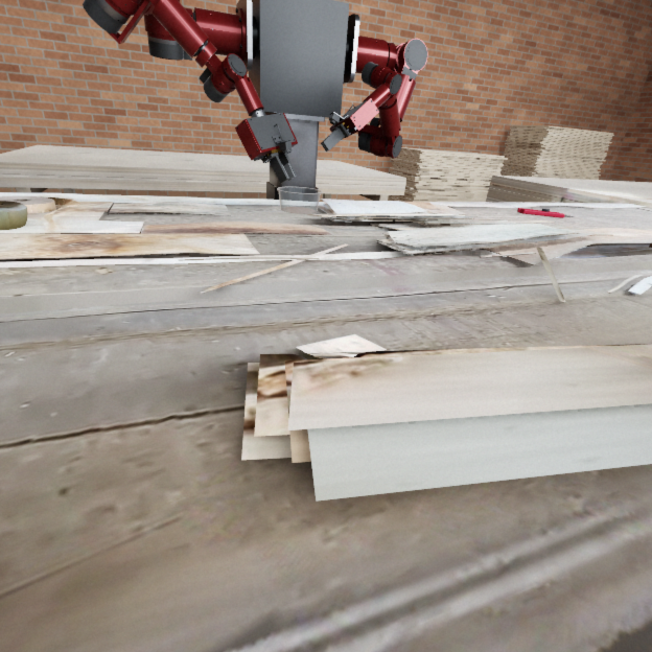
How far is point column 18, row 206 from me, looking through this camera? No need to be exact.
27 inches.
Estimate the camera's range to point column 562, row 394. No need to be exact.
12 inches.
Report the depth value at point column 408, row 448. No need to be exact.
10 inches.
What distance is the clear plastic cup at column 302, row 203 from the camera at? No need to be exact.
42 inches.
I want to know how far the clear plastic cup at column 302, row 203 is from the brown streaked veneer at column 217, row 228. No need to be exact.
13 inches.
